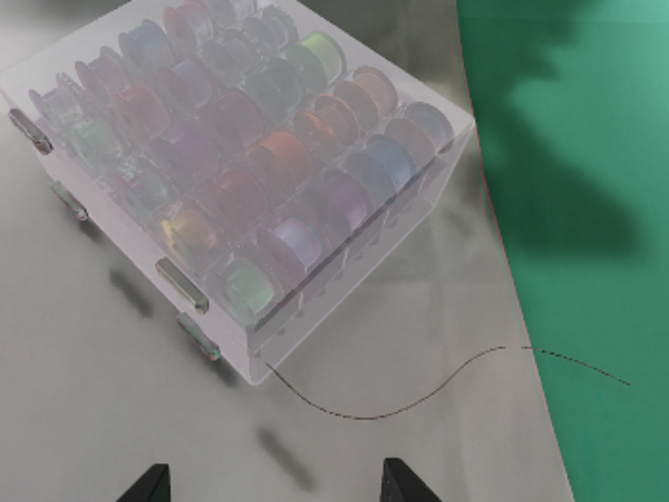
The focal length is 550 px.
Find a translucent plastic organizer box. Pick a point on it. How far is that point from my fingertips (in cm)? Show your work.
Where the fingertips would meet: at (275, 488), depth ≈ 10.4 cm
Translucent plastic organizer box: at (290, 114), depth ≈ 16.7 cm
Forward = object depth - fingertip depth = 16.7 - 10.4 = 6.3 cm
Right of the fingertips ≈ 0.3 cm
Down from the fingertips ≈ -8.2 cm
Distance = sqrt(forward^2 + right^2 + down^2) = sqrt(6.3^2 + 0.3^2 + (-8.2)^2) = 10.3 cm
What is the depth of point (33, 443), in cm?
16.2
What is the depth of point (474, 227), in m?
0.21
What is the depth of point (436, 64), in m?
0.26
